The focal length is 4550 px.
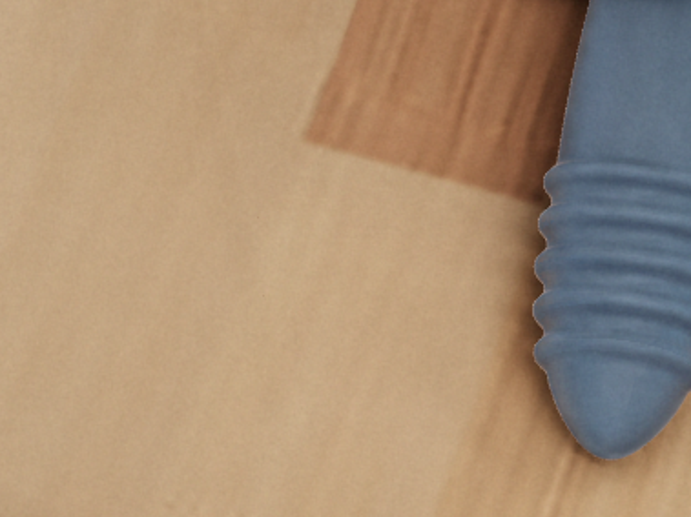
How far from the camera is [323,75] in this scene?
56.4 cm

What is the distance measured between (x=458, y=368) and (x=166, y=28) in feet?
0.198

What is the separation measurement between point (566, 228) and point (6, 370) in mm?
70

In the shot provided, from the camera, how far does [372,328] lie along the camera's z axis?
1.794ft

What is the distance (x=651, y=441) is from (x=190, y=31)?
80mm

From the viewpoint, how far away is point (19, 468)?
0.540 meters

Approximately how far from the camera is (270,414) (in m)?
0.542

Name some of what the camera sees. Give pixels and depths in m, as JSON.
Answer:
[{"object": "blue handled spoon", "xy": [668, 230], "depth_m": 0.533}]

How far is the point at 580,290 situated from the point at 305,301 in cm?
3.7

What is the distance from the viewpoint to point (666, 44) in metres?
0.542

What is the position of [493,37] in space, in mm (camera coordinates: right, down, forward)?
(18, -28, 565)

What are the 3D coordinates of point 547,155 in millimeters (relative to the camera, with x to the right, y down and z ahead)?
(25, -13, 557)

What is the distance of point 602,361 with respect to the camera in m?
0.531

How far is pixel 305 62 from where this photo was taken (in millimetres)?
565

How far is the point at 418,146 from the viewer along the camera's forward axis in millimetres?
558
